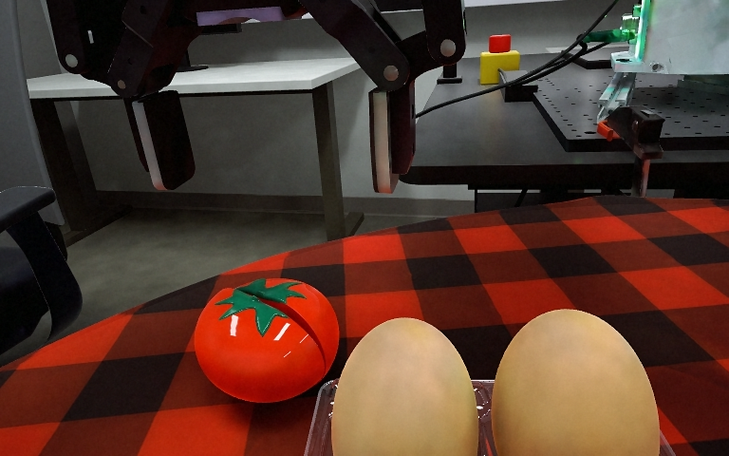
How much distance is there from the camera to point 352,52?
0.516 ft

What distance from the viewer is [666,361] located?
21.7 cm

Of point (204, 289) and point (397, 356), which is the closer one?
point (397, 356)

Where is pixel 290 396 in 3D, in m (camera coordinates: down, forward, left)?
(0.066, 0.192, 0.029)

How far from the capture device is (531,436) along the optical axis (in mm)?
126

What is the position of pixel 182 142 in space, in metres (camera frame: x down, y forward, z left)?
(-0.035, 0.204, 0.076)

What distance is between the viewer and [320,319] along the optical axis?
19.5 centimetres

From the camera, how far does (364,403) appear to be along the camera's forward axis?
128 mm

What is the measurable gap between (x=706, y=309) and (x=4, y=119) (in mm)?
1204

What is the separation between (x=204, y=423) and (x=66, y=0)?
0.166m

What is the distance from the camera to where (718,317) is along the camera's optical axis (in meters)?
0.244

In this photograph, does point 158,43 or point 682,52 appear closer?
point 158,43

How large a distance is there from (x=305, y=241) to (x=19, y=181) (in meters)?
1.221

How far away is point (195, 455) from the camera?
0.609 feet

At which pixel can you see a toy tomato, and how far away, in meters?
(257, 342), 0.184 meters

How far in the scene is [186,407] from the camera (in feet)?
0.688

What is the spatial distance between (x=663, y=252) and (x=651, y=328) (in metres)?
0.091
